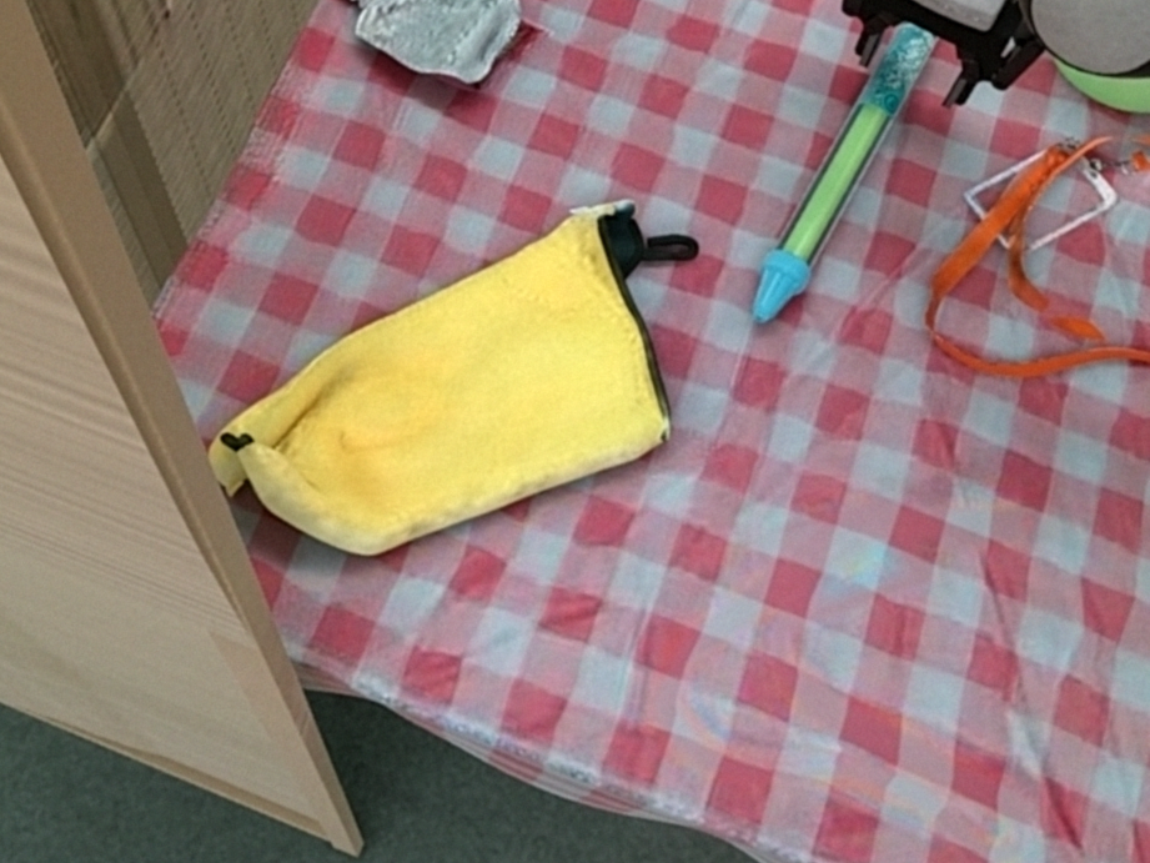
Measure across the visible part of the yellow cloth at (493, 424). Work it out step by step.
Actual span ~ 14.6 cm
Endpoints: (423, 299), (533, 494)
Span in pixels = sqrt((533 - 423)**2 + (494 - 299)**2) = 224 px
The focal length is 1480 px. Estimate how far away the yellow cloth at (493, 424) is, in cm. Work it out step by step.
Distance = focal length * actual span / span in pixels = 1480 * 14.6 / 224 = 96.5 cm
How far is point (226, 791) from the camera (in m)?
1.448
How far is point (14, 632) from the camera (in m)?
1.011
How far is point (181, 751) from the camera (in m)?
1.348
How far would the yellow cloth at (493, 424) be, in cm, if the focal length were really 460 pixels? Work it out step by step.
Distance = focal length * actual span / span in pixels = 460 * 14.6 / 224 = 30.0 cm
